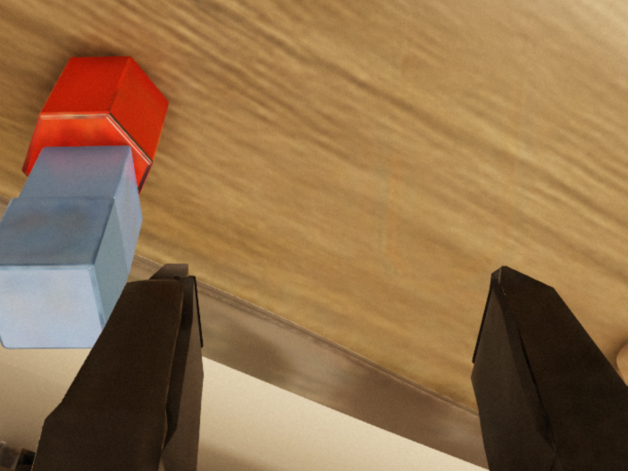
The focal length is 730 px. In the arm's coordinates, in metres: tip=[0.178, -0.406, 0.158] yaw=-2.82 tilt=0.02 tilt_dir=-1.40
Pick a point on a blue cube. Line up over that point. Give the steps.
Blue cube: pixel (80, 269)
Spot straight below the gripper: (313, 19)
Error right in the image ~ -0.060 m
Error up in the image ~ -0.024 m
Image right, in the arm's axes = (cos(yaw), sin(yaw)) = (cos(-2.82), sin(-2.82)) = (-0.949, -0.316)
Image up, in the arm's axes = (-sin(yaw), cos(yaw)) = (0.316, -0.949)
Move = error right * image right + error up * image up = -0.060 * (-0.949, -0.316) + (-0.024) * (0.316, -0.949) = (0.049, 0.042) m
Goal = tip + move = (0.178, -0.406) + (0.049, 0.042) = (0.227, -0.364) m
Length of the move = sqrt(0.049**2 + 0.042**2) = 0.065 m
Already lined up (within 0.02 m)? 0.065 >= 0.02, so no
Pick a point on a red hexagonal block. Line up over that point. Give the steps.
Red hexagonal block: pixel (100, 99)
Spot straight below the gripper: (313, 19)
Error right in the image ~ -0.068 m
Error up in the image ~ -0.013 m
Image right, in the arm's axes = (cos(yaw), sin(yaw)) = (cos(-2.82), sin(-2.82)) = (-0.949, -0.316)
Image up, in the arm's axes = (-sin(yaw), cos(yaw)) = (0.316, -0.949)
Move = error right * image right + error up * image up = -0.068 * (-0.949, -0.316) + (-0.013) * (0.316, -0.949) = (0.060, 0.034) m
Goal = tip + move = (0.178, -0.406) + (0.060, 0.034) = (0.238, -0.372) m
Length of the move = sqrt(0.060**2 + 0.034**2) = 0.069 m
Already lined up (within 0.02 m)? 0.069 >= 0.02, so no
